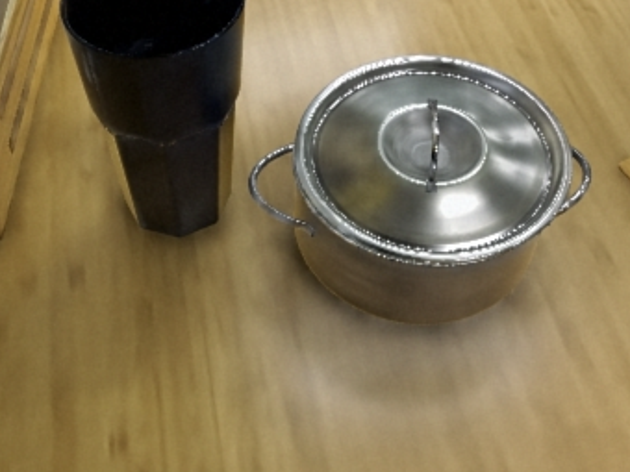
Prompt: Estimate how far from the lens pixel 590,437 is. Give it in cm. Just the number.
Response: 39

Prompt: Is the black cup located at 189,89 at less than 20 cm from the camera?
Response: No.

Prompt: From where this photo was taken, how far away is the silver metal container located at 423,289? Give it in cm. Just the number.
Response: 39

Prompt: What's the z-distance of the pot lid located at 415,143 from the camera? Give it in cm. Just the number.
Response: 42

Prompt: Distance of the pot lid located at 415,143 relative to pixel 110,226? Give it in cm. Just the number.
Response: 16

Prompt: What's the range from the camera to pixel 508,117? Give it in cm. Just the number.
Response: 42

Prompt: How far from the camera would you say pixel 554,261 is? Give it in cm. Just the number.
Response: 45

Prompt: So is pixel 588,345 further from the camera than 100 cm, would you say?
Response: No.

